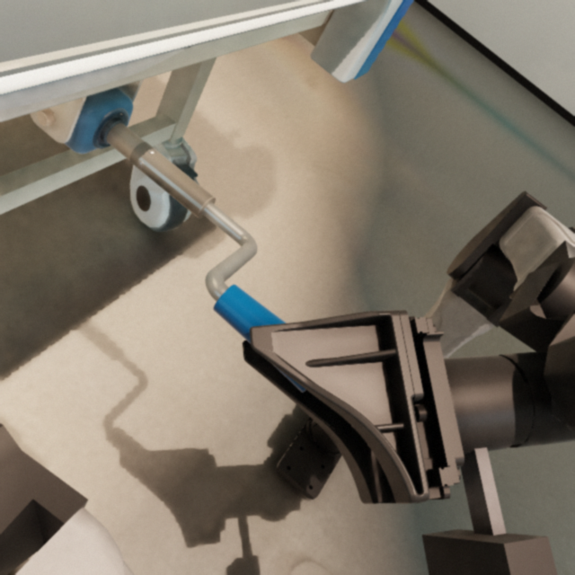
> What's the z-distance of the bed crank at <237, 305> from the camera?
32.1 centimeters
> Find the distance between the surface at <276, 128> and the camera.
137.5 centimeters
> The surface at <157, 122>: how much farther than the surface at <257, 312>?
50.5 centimeters
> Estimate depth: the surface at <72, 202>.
92.5 centimeters
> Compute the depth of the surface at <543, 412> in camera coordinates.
32.1 centimeters
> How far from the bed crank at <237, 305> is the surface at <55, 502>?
14.3 centimeters
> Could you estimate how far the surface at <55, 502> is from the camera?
21.2 centimeters
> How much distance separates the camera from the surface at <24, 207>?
87.4 centimeters
